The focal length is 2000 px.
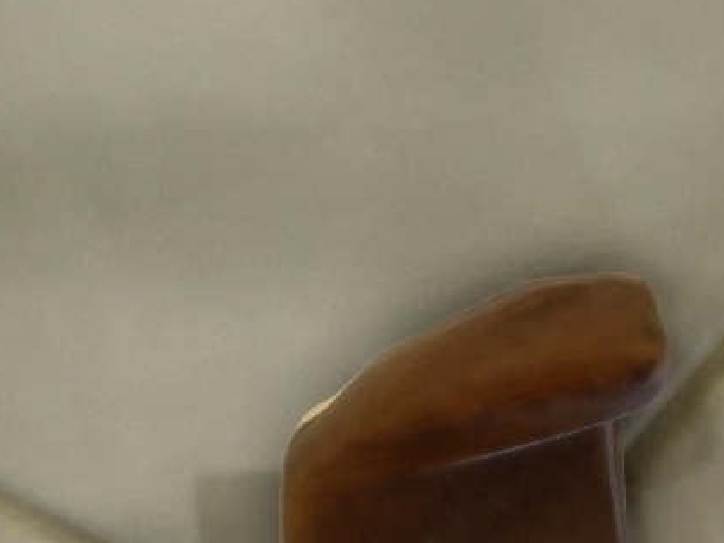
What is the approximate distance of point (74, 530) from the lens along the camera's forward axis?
0.510 ft

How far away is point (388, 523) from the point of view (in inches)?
4.81

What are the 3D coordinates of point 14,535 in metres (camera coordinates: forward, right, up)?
(0.155, -0.026, -0.020)

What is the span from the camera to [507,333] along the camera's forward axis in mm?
120

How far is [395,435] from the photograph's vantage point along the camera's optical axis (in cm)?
11.8

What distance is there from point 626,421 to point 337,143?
0.031 metres

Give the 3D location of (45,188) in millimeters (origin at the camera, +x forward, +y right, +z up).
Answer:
(140, -22, 6)

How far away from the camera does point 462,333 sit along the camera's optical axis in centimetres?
12.1

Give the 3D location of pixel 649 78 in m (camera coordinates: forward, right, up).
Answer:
(0.134, 0.019, 0.013)

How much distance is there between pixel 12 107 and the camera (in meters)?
0.137

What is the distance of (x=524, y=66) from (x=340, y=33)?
0.041 feet

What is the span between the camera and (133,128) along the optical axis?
137 millimetres

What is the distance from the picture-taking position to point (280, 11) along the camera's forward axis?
13.2 cm

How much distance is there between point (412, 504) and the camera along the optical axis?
123mm
